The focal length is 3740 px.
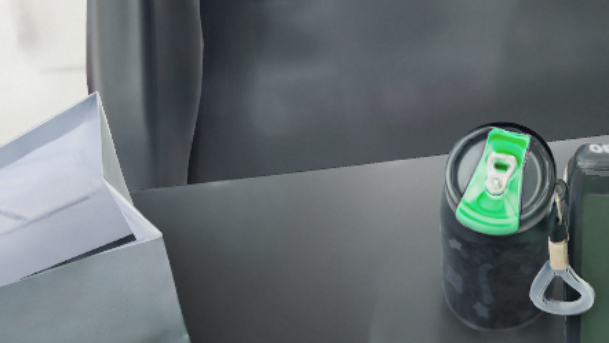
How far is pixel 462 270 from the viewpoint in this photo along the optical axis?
7.329ft

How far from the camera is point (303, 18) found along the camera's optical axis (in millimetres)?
2734

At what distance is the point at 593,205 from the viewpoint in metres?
2.29

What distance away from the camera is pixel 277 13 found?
8.974 ft

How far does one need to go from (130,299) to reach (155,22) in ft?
1.44

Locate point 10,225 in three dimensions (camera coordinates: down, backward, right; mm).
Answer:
(32, -2263, -177)

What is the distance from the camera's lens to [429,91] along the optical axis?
8.882 ft

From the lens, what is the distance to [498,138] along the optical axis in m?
2.17

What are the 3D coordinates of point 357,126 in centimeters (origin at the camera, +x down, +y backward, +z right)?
(-3.3, -269.6, 3.8)

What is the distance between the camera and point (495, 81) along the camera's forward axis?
2709mm

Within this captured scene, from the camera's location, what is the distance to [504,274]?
2.22m

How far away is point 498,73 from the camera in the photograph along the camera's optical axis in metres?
2.71

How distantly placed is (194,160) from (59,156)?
47.8cm

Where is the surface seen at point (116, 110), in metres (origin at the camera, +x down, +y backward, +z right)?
(-0.041, -2.561, -0.128)
